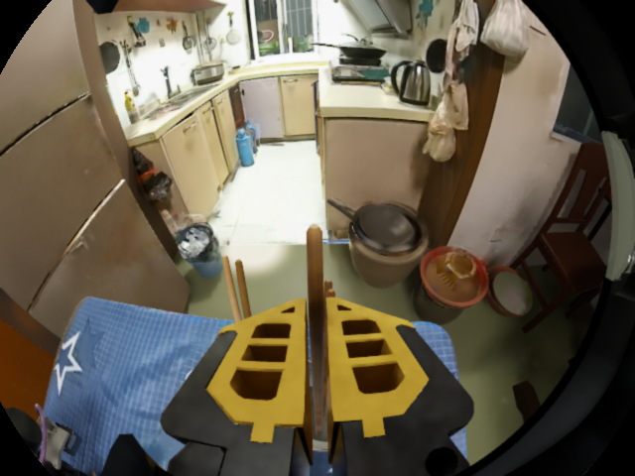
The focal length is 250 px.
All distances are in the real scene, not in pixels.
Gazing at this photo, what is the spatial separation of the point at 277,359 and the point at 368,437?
38 mm

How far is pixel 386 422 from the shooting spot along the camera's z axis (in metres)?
0.032

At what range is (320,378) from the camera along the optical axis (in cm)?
12.1

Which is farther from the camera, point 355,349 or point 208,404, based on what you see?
point 355,349

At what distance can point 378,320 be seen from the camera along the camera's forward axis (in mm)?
70

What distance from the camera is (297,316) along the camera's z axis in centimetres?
7.5

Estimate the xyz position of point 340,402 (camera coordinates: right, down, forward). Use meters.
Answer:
(0.004, 0.030, 0.038)

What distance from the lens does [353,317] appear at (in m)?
0.073

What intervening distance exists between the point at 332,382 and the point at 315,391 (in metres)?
0.109

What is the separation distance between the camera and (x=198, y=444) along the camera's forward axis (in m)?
0.026

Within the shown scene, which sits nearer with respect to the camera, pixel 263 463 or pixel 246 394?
pixel 263 463

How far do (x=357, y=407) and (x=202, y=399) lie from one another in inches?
1.16

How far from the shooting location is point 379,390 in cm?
5.7

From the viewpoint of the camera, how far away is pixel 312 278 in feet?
0.270

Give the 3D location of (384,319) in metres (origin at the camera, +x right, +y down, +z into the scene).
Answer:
(0.021, 0.025, 0.071)

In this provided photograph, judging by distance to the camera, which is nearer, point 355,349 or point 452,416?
point 452,416
